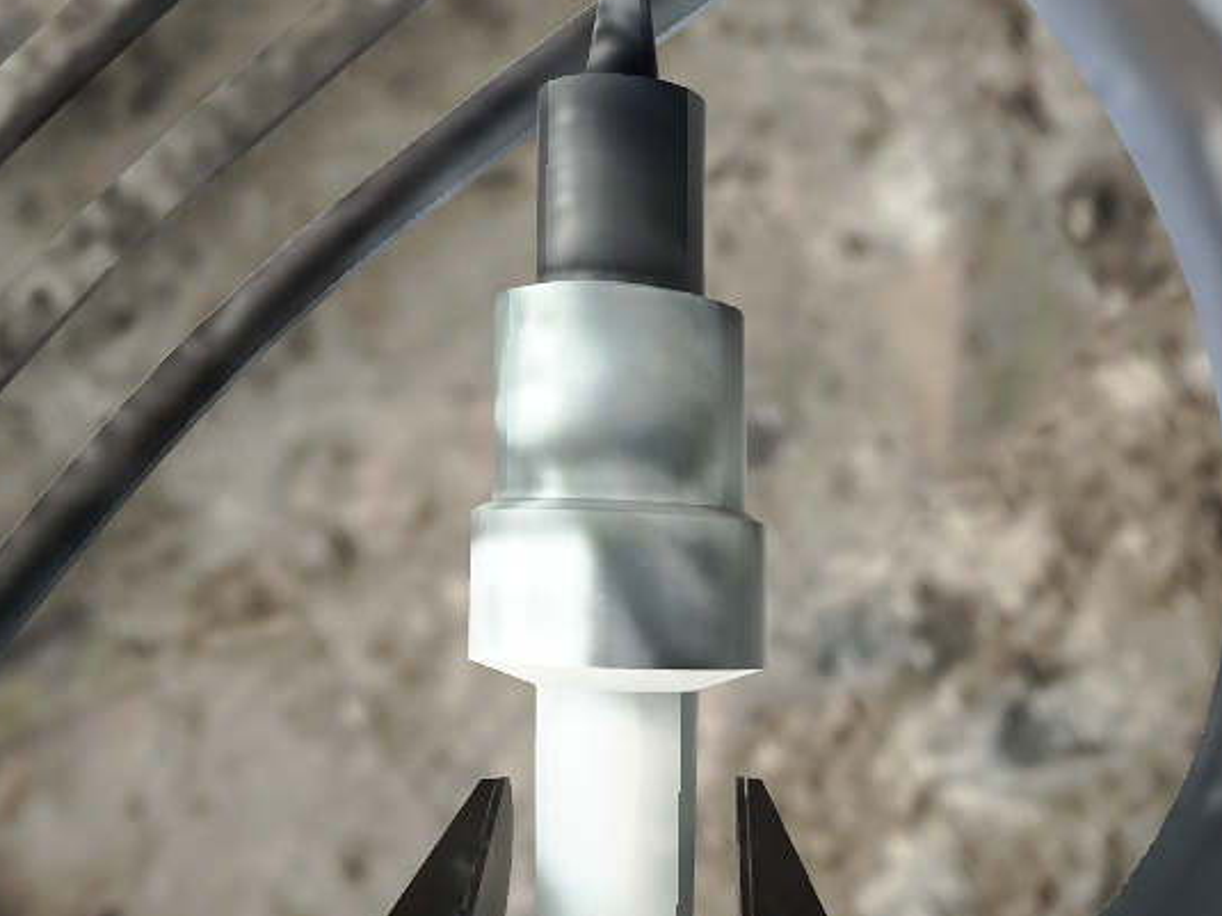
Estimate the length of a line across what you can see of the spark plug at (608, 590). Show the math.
Real size ~ 2.1 cm
Endpoints: (470, 590), (766, 590)
Size in pixels = 766 - 470 = 296 px
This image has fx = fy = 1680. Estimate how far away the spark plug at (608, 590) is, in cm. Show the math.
Depth = focal length * real size / size in pixels = 1680 * 2.1 / 296 = 11.9 cm
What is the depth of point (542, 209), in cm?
12.3
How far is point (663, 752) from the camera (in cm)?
11.7
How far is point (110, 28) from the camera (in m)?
0.202
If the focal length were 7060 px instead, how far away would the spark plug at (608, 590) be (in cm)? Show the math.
Depth = focal length * real size / size in pixels = 7060 * 2.1 / 296 = 50.1 cm
